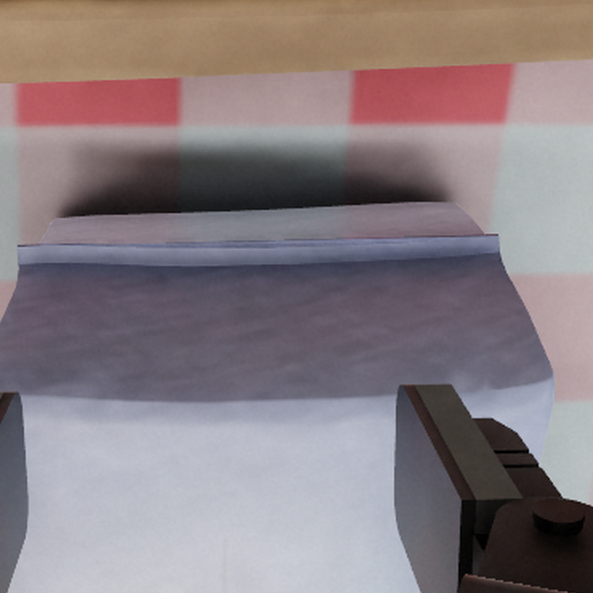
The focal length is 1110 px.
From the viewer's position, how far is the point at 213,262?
0.772 feet

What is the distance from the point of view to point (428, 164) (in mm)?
281

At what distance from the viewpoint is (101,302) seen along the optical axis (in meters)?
0.221

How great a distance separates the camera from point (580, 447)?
32.8cm

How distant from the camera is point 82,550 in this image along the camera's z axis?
208mm

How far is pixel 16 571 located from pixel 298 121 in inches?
4.91

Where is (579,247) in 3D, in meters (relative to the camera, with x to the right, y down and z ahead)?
(0.074, -0.013, 0.298)

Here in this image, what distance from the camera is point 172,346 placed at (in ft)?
0.696

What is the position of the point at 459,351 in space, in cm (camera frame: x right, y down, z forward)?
(3.1, 1.0, 21.4)

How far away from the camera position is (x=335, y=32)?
0.156 metres

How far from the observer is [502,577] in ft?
0.340

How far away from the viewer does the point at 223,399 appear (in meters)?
0.201

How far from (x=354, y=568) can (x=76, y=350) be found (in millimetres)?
67

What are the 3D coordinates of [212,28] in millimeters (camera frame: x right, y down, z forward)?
(-12, -37, 153)
